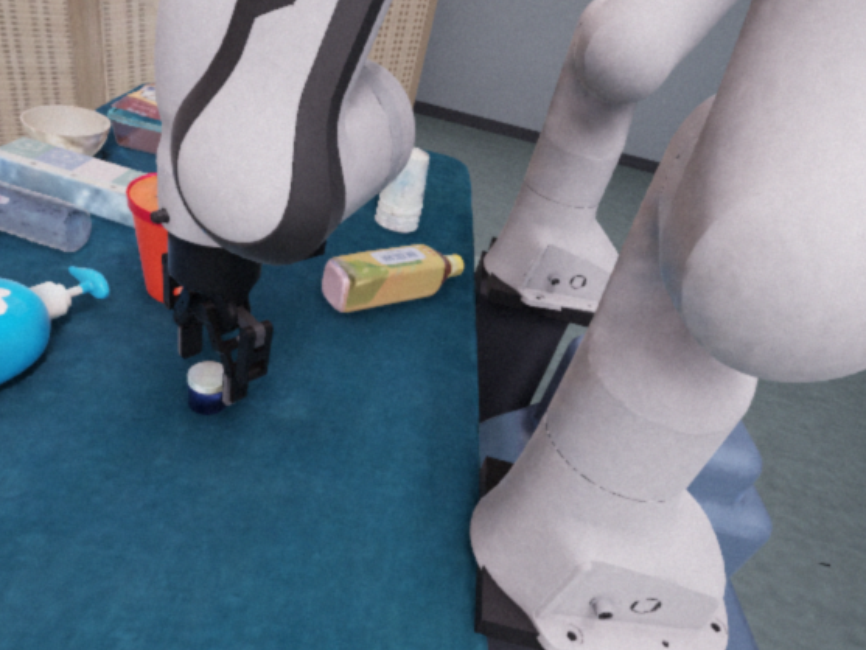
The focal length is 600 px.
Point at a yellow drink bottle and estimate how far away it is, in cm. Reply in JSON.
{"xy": [425, 277], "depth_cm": 80.0}
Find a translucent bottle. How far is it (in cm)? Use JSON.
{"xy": [66, 235], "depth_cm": 71.2}
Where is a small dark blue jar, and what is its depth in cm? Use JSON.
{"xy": [209, 406], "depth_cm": 57.3}
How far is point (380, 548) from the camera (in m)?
0.507
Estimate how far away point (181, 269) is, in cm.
46.7
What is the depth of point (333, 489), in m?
0.545
